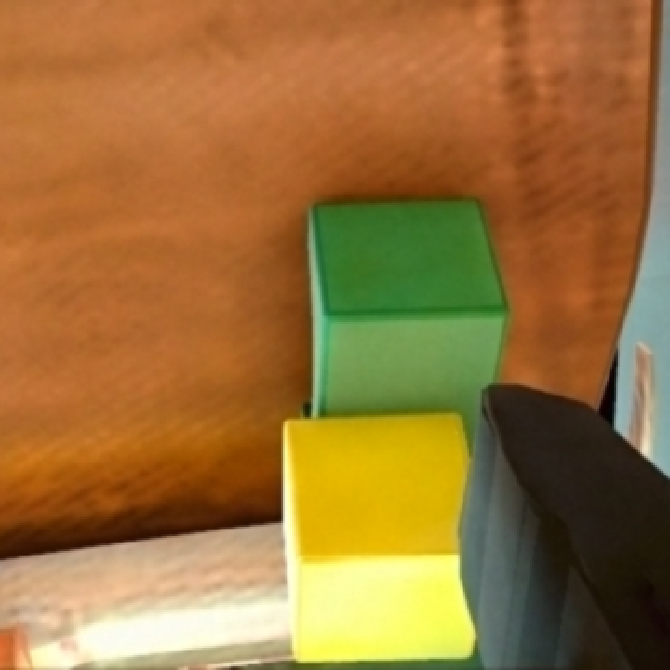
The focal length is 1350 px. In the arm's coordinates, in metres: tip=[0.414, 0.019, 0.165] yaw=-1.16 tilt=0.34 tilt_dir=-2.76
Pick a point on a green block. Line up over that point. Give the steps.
Green block: at (404, 350)
Going straight down, the gripper lands at: (199, 26)
Gap right in the picture ≈ 0.034 m
Gap up in the picture ≈ -0.041 m
Picture right, in the arm's axes = (cos(yaw), sin(yaw)) = (cos(-1.16), sin(-1.16)) = (0.399, -0.917)
Picture up, in the arm's axes = (-sin(yaw), cos(yaw)) = (0.917, 0.399)
Move = gap right × picture right + gap up × picture up = 0.034 × (0.399, -0.917) + (-0.041) × (0.917, 0.399) = (-0.024, -0.048) m
New position = tip + move = (0.414, 0.019) + (-0.024, -0.048) = (0.390, -0.029) m
Distance to move = √((-0.024)² + (-0.048)²) = 0.054 m
Lined up before the move (within 0.02 m)? 0.054 ≥ 0.02, so no
